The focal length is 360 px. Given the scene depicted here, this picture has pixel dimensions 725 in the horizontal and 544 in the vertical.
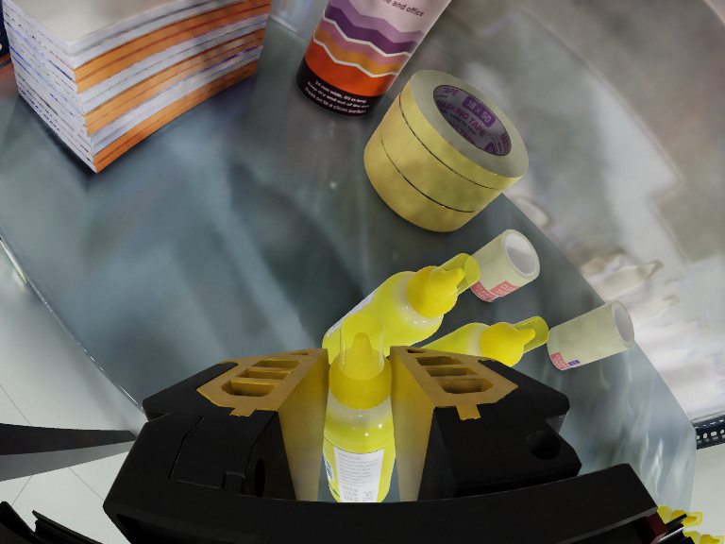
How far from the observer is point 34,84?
160 mm

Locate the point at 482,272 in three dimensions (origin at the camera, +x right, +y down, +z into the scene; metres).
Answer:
(0.098, 0.000, 0.279)

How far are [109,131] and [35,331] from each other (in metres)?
1.040

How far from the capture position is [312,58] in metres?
0.283

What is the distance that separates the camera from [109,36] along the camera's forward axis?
0.442 feet

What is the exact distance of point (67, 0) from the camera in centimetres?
12.4

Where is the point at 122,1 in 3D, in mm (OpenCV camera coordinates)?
(-151, -170, 141)

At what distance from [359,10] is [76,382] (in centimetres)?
111.5

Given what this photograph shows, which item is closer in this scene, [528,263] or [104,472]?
[528,263]

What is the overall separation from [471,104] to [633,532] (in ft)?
1.070

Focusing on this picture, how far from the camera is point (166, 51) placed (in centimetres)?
18.4

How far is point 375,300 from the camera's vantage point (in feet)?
0.515

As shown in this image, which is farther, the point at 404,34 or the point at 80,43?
the point at 404,34

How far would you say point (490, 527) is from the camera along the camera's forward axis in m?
0.029

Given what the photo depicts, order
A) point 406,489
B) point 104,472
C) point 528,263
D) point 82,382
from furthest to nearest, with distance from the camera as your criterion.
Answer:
point 82,382 → point 104,472 → point 528,263 → point 406,489

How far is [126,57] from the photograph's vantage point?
6.16 inches

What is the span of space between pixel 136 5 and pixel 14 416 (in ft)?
3.791
